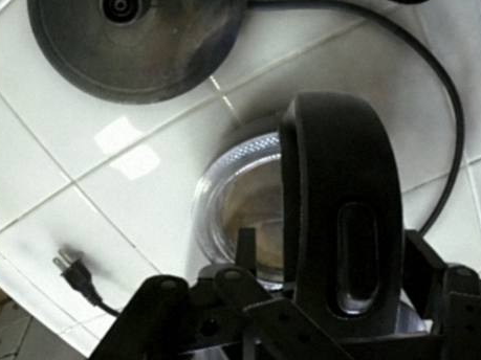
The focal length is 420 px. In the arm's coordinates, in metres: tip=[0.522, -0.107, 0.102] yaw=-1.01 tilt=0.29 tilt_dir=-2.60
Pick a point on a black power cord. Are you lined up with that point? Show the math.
Black power cord: pixel (285, 3)
Going straight down, the gripper lands at: (310, 162)
Error right in the image ~ -0.014 m
Error up in the image ~ 0.073 m
Image right, in the arm's axes = (cos(yaw), sin(yaw)) = (cos(-1.01), sin(-1.01)) = (0.532, -0.847)
Image up, in the arm's axes = (-sin(yaw), cos(yaw)) = (0.847, 0.532)
Move = error right * image right + error up * image up = -0.014 * (0.532, -0.847) + 0.073 * (0.847, 0.532) = (0.054, 0.051) m
Target = tip + move = (0.522, -0.107) + (0.054, 0.051) = (0.576, -0.056) m
Distance to move = sqrt(0.054**2 + 0.051**2) = 0.074 m
Lined up (within 0.02 m)? 0.074 >= 0.02, so no
